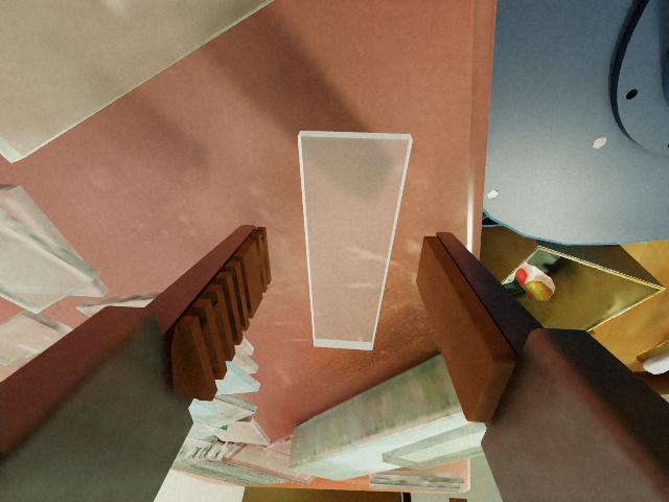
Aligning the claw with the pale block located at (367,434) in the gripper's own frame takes 1.4 cm to the right and 11.7 cm down.
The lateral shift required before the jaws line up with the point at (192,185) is 4.5 cm to the left.
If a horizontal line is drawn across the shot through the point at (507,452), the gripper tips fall above it.
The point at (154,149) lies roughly 5.9 cm from the fingertips.
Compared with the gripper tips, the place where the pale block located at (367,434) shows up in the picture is lower.
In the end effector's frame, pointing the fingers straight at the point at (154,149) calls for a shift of 5.2 cm to the left and 2.5 cm up.
